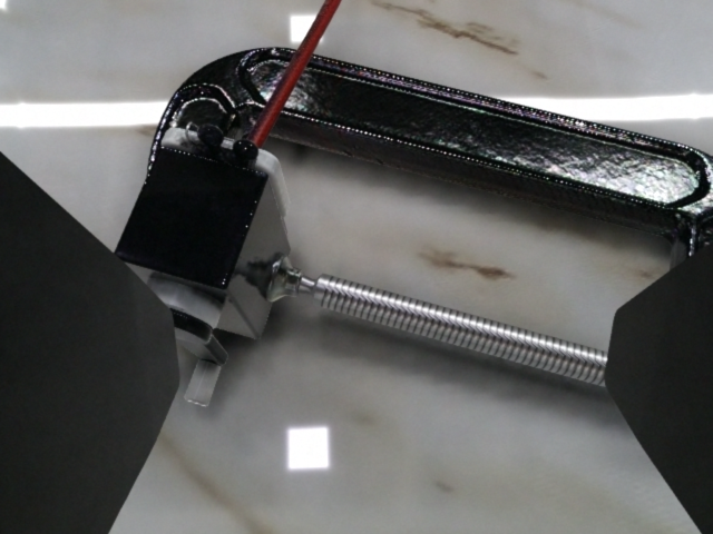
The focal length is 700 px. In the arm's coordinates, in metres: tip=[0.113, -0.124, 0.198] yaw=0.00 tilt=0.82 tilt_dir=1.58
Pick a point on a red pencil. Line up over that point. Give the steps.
Red pencil: at (300, 63)
Going straight down, the gripper lands at: (370, 493)
Gap right in the image ≈ -0.032 m
Gap up in the image ≈ 0.187 m
Image right, in the arm's axes = (cos(yaw), sin(yaw)) = (cos(0.00), sin(0.00)) = (1.000, 0.000)
Image up, in the arm's axes = (-sin(yaw), cos(yaw)) = (0.000, 1.000)
Move = gap right * image right + gap up * image up = -0.032 * (1.000, 0.000) + 0.187 * (0.000, 1.000) = (-0.032, 0.187) m
Goal = tip + move = (0.113, -0.124) + (-0.032, 0.187) = (0.081, 0.063) m
Length of the move = sqrt((-0.032)^2 + 0.187^2) = 0.190 m
Already lined up (within 0.02 m)? 0.190 >= 0.02, so no
